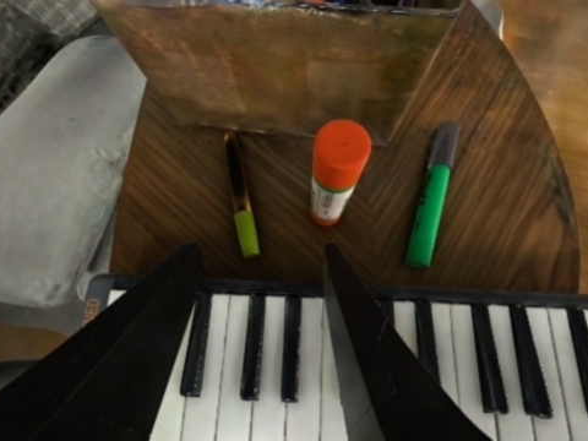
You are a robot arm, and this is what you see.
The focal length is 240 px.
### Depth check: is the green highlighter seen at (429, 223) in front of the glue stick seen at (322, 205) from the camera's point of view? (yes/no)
no

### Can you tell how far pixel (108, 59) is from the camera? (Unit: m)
It's about 0.587 m away.

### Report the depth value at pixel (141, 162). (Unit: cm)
22.3 cm, roughly.

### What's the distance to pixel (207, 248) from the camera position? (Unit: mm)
Roughly 199 mm.

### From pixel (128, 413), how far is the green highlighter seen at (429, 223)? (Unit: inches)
Looks like 7.5 in.

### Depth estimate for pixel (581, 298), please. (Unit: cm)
Depth: 13.6 cm.

